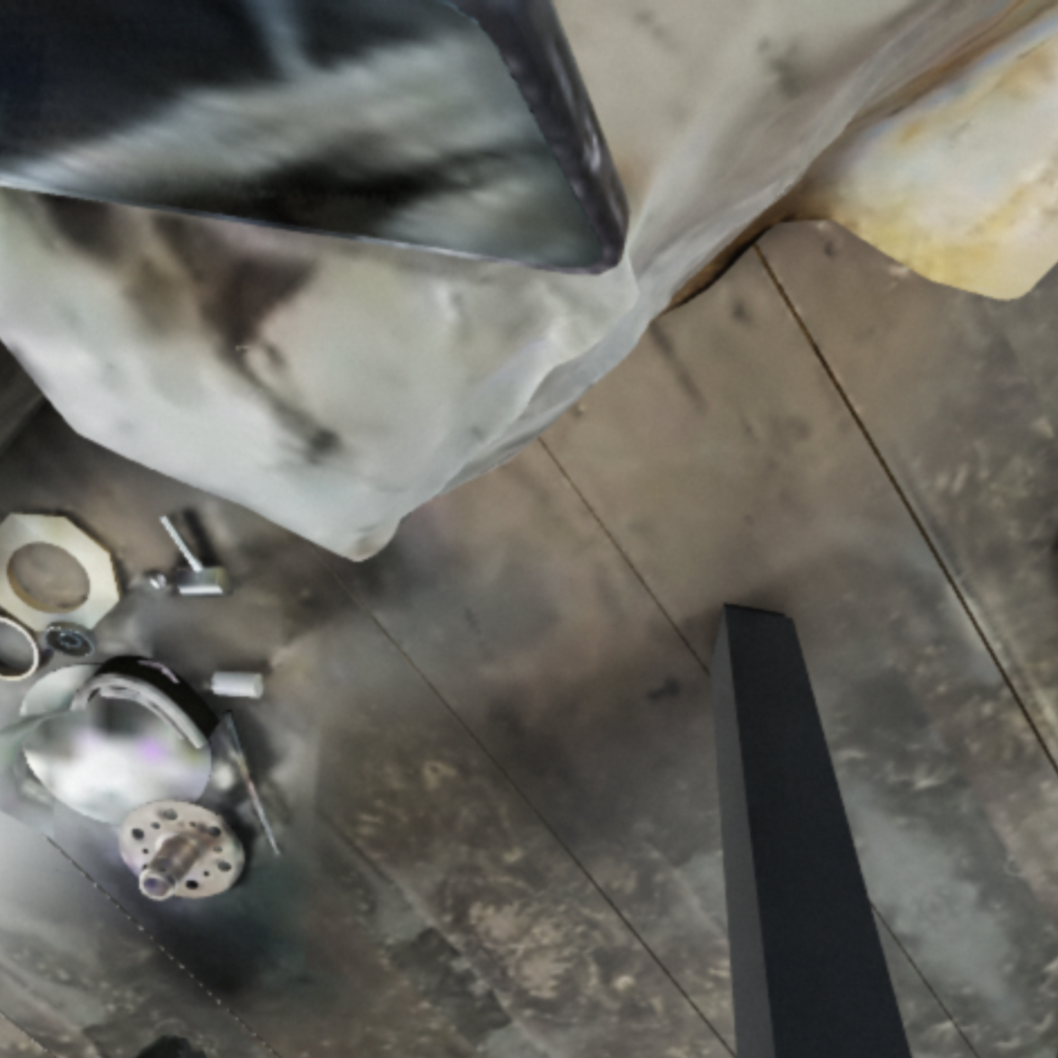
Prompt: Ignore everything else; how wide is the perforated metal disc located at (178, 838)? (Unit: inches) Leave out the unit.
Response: 4.0

